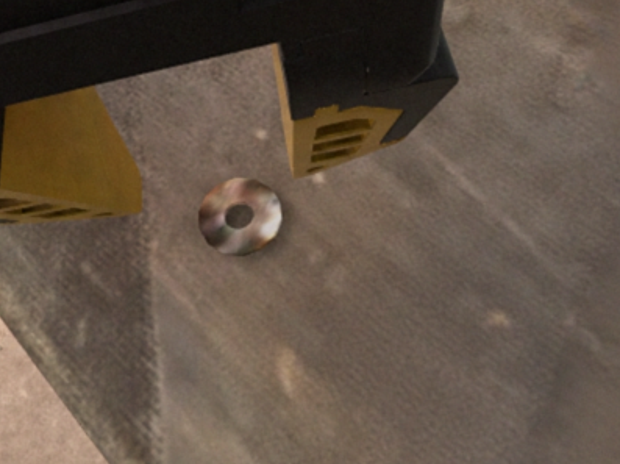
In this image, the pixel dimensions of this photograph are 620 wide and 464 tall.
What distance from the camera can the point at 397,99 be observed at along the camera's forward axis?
7.7cm

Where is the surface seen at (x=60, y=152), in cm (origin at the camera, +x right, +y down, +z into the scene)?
(-5.4, -1.7, 9.9)

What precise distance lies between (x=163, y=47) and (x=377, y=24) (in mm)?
24

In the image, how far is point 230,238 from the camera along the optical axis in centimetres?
16.6

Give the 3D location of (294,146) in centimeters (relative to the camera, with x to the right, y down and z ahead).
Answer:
(-0.3, -1.6, 9.4)

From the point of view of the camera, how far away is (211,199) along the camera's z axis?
6.76 inches

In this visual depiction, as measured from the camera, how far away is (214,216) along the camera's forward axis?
0.555 ft

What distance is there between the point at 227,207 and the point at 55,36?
4.80 inches

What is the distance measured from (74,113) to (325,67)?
0.07m

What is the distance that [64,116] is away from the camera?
4.11 inches

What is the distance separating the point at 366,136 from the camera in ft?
0.33

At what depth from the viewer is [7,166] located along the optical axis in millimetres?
81

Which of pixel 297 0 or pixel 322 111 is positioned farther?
pixel 322 111

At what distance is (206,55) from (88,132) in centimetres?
7.3

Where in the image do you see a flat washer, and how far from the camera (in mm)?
(225, 197), 172 mm

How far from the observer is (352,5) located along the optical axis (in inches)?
2.10
